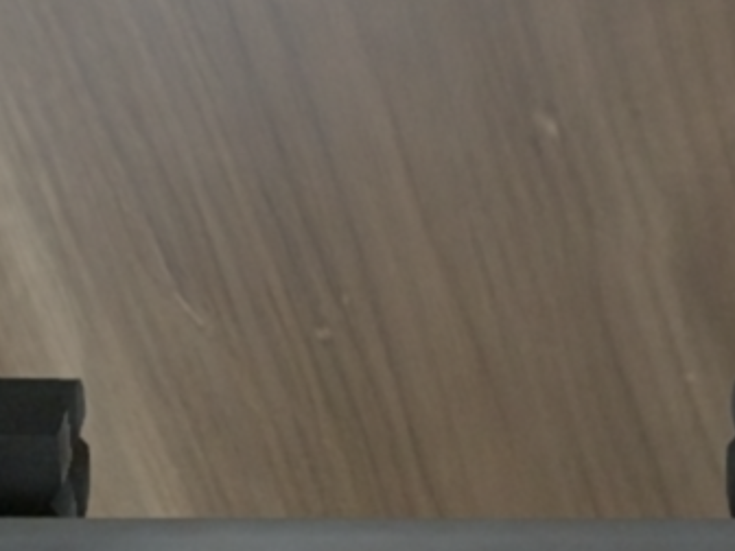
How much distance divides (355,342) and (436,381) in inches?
0.89

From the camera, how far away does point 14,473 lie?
20.1cm

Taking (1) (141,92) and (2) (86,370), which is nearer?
(1) (141,92)

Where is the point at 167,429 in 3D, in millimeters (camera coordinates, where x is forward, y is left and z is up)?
(447, 50, -38)

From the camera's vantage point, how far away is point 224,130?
1.358 ft

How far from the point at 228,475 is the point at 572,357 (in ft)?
0.298

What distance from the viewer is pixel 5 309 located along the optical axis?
0.433m

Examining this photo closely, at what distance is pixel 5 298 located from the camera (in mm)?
432

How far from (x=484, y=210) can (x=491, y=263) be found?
0.014 meters

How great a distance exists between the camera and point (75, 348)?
43.8 cm

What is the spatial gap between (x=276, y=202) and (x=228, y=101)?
2.7 centimetres

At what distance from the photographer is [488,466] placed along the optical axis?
17.78 inches

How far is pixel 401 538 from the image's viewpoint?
16.1cm

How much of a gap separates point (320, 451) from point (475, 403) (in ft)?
0.134

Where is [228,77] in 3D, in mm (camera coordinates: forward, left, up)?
(409, 31, 45)

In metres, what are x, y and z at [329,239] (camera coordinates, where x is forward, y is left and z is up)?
(0.425, 0.009, 0.008)

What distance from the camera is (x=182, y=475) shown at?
0.453m

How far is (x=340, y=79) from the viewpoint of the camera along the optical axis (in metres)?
0.409

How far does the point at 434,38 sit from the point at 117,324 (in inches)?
4.09
